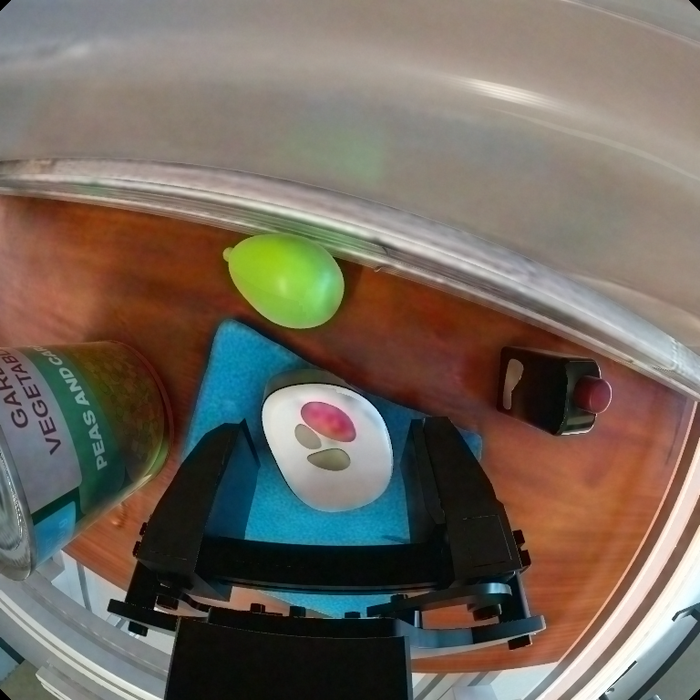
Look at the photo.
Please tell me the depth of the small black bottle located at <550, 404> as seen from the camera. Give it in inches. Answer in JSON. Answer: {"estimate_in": 3.3}
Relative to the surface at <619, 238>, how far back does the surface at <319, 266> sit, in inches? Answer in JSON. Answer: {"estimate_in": 1.7}
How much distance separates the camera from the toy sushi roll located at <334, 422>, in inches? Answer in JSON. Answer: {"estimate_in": 3.2}
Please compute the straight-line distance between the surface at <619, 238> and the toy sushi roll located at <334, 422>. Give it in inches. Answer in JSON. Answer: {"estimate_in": 3.0}
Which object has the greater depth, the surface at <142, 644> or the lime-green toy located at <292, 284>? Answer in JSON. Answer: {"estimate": "surface at <142, 644>"}
